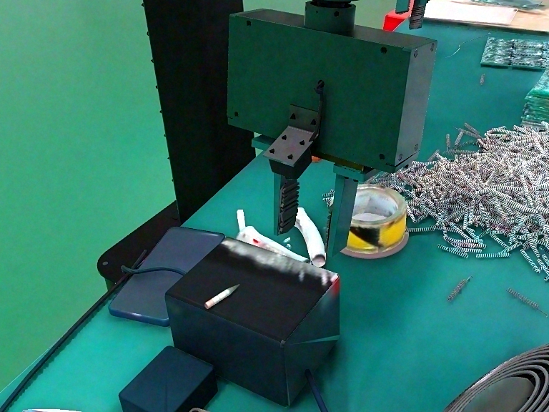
- I'm wondering how far the green circuit board located at 525,50 is from the flat beige board located at 529,24.
A) 8.9 centimetres
B) 14.8 centimetres
C) 24.5 centimetres
- B)
- Can you tell how far the green circuit board located at 525,50 is from the camera?
A) 134.6 centimetres
B) 67.4 centimetres
C) 268.8 centimetres
- A)
- Can you estimate how far the black soldering station located at 246,339 is from pixel 335,147?
A) 21.8 centimetres
B) 45.0 centimetres
- A)
